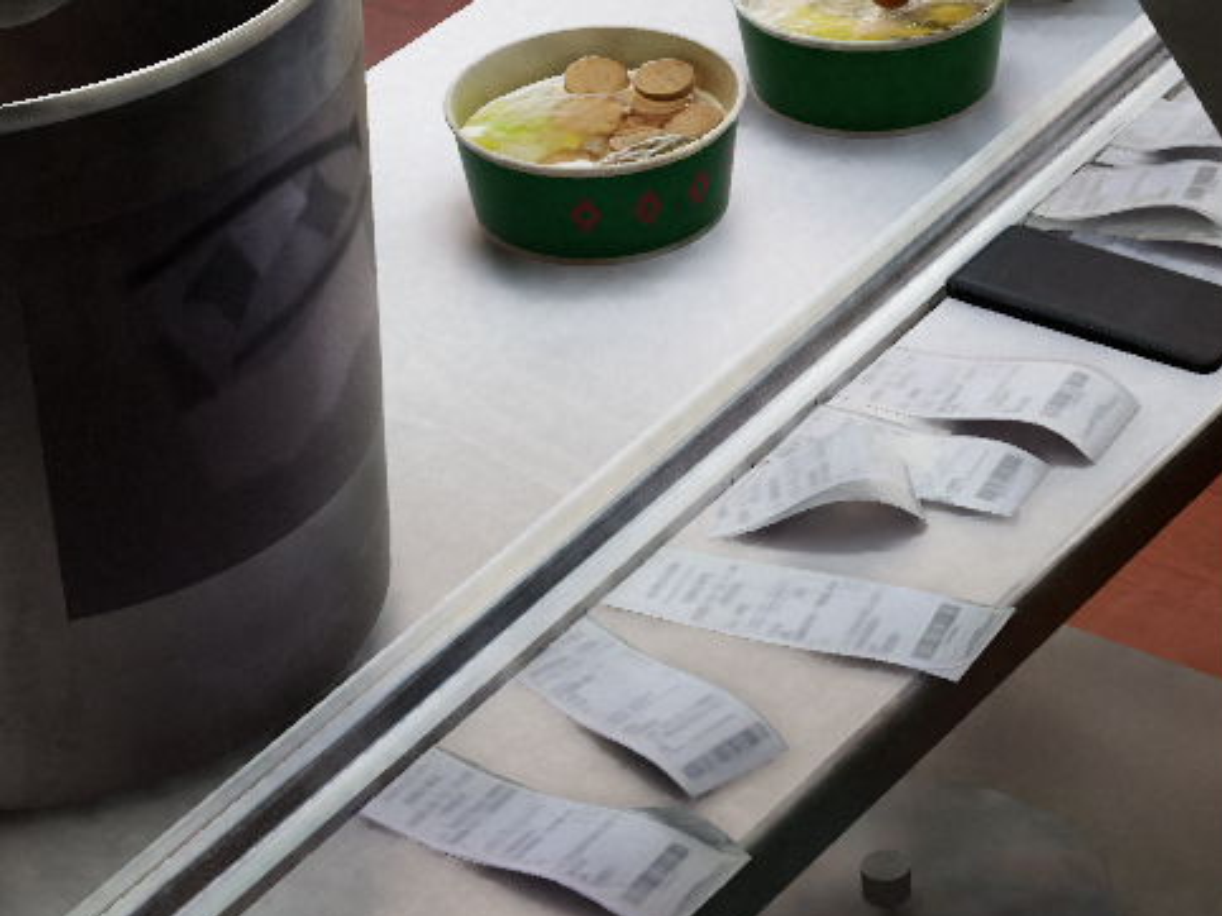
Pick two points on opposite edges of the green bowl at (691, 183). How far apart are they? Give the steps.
Actual size ≈ 14.9 cm
Edges: (458, 145), (736, 145)
Apparent size = 736 - 458 = 278 px
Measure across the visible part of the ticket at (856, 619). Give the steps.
Actual size ≈ 18.0 cm
Edges: (630, 576), (986, 645)
Apparent size = √((986 - 630)² + (645 - 576)²) = 363 px
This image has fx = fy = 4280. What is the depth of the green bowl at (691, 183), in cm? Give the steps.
Depth = focal length · actual size / apparent size = 4280 · 14.9 / 278 = 229.4 cm
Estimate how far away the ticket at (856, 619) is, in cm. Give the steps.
Depth = focal length · actual size / apparent size = 4280 · 18.0 / 363 = 212.2 cm
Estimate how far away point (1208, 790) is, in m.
2.960
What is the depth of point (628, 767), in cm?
193.2
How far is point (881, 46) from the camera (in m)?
2.348
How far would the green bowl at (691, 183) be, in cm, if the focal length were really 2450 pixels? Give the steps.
Depth = focal length · actual size / apparent size = 2450 · 14.9 / 278 = 131.3 cm
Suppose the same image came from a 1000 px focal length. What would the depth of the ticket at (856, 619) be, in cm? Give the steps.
Depth = focal length · actual size / apparent size = 1000 · 18.0 / 363 = 49.6 cm
